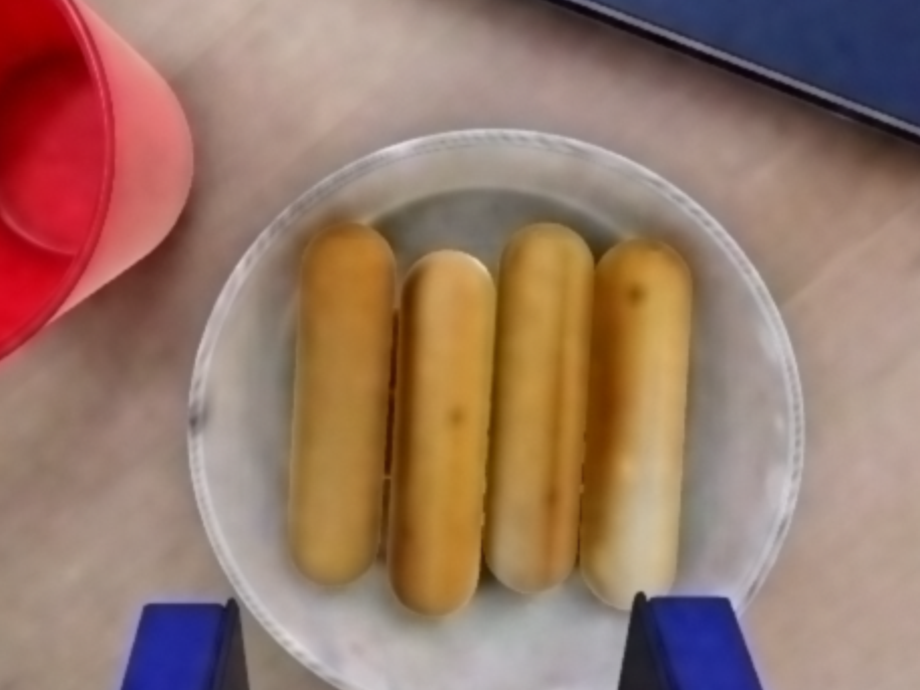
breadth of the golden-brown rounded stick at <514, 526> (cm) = 1.8
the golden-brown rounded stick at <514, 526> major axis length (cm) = 7.2
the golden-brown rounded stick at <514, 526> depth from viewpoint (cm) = 17.1
